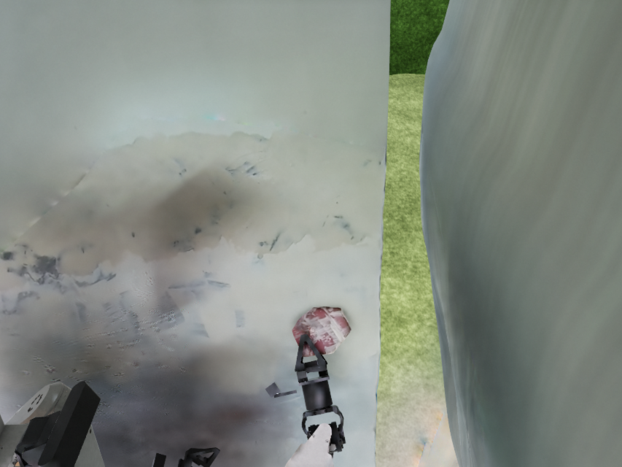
[INFO] Distance (the spot at pixel (381,106), the marbled pink slab @ (324,333)): 50.2 cm
[INFO] the marbled pink slab @ (324,333) distance from lens: 129.1 cm
[INFO] the spot at pixel (264,218) z distance from camera: 119.4 cm
[INFO] estimated depth of the spot at pixel (380,195): 117.2 cm
